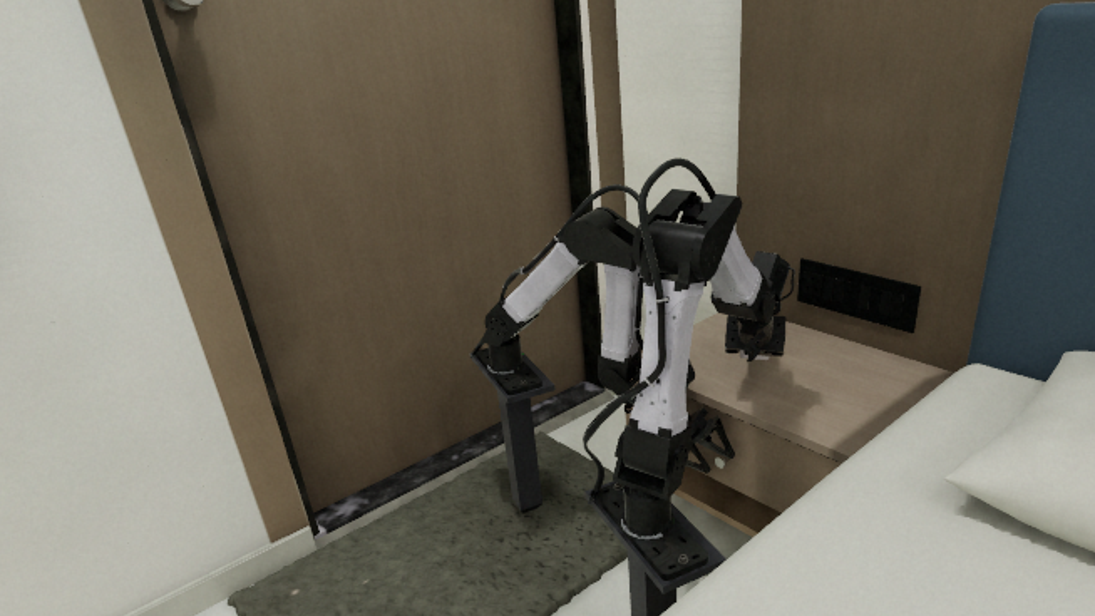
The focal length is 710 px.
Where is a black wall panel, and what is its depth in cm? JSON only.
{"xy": [866, 302], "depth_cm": 140.7}
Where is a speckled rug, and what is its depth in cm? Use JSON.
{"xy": [488, 585], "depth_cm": 135.2}
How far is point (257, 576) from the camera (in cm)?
140.0
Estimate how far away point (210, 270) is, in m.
1.19
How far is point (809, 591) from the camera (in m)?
0.75
